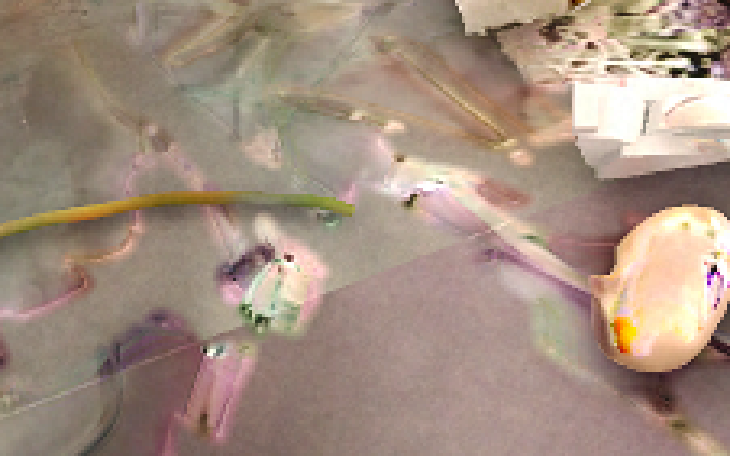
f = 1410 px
the white plastic holder seen at (x=660, y=130) z distance from camera:
65 cm.
the spot at pixel (x=605, y=334) z distance from camera:
59 cm.
the spot at pixel (x=524, y=4) z distance from camera:
74 cm.
the spot at pixel (x=289, y=202) z distance from camera:
70 cm.
the spot at pixel (x=625, y=273) z distance from camera:
61 cm.
the spot at pixel (x=725, y=118) z distance from camera:
64 cm.
the spot at pixel (x=595, y=105) camera depth:
65 cm.
